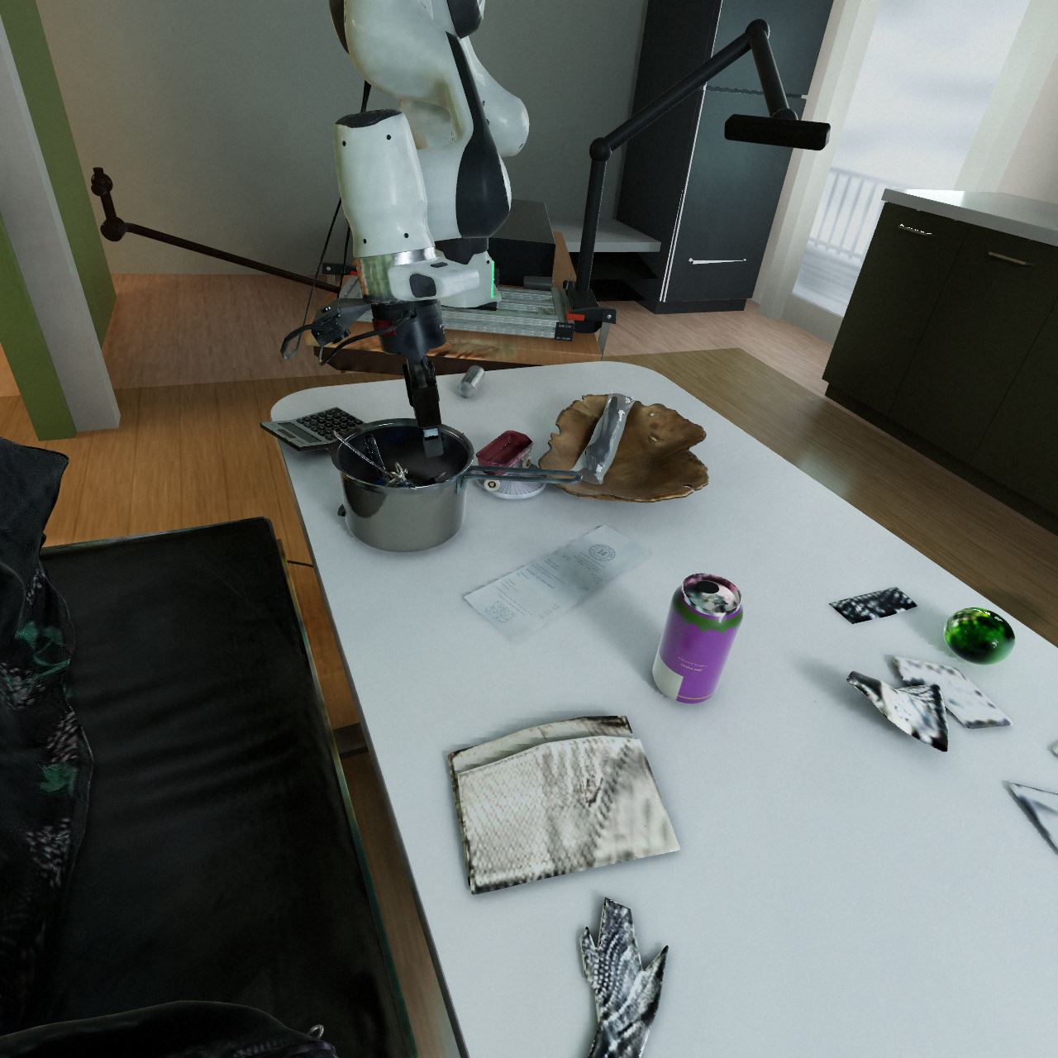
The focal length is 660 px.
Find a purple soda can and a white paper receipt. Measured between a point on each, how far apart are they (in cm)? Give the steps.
Purple soda can: at (698, 609), depth ~ 59.2 cm
White paper receipt: at (555, 577), depth ~ 79.7 cm
Difference in the image plane ~ 12.1 cm
Depth difference = 79.7 - 59.2 = 20.5 cm
Straight-line distance = sqrt(difference in the image plane**2 + depth difference**2) = sqrt(12.1**2 + 20.5**2) = 23.8 cm
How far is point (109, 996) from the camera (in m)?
0.599
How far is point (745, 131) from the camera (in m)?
1.126
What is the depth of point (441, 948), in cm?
46.1
